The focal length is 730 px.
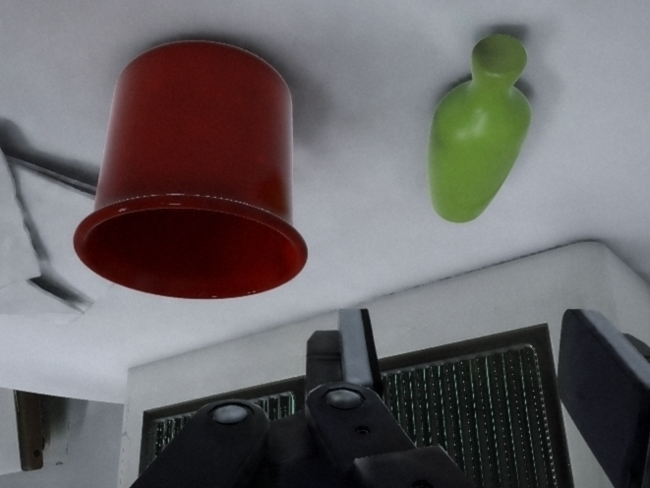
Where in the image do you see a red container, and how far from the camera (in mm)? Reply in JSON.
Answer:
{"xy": [209, 142], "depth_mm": 266}

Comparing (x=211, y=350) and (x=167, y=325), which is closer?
(x=167, y=325)

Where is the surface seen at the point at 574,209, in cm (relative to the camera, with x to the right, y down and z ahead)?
(14.5, -2.0, 43.3)

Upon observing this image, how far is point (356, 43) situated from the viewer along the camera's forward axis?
298mm

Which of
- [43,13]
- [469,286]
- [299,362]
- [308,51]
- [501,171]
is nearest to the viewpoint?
[43,13]

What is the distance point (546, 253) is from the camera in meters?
0.478

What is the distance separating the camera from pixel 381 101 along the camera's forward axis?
1.096ft

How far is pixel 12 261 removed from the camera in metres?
0.434

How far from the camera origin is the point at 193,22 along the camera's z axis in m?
0.283

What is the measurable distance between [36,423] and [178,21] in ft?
3.345

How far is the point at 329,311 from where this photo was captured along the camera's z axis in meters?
0.581

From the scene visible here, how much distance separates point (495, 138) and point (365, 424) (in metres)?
0.219

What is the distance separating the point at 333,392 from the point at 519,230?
0.359 meters

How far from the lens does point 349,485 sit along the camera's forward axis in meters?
0.097

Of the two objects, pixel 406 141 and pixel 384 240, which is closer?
pixel 406 141

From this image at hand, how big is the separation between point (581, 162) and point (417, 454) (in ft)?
1.056

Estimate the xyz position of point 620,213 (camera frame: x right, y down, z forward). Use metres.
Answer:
(0.173, -0.018, 0.439)

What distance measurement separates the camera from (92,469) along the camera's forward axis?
1146 mm
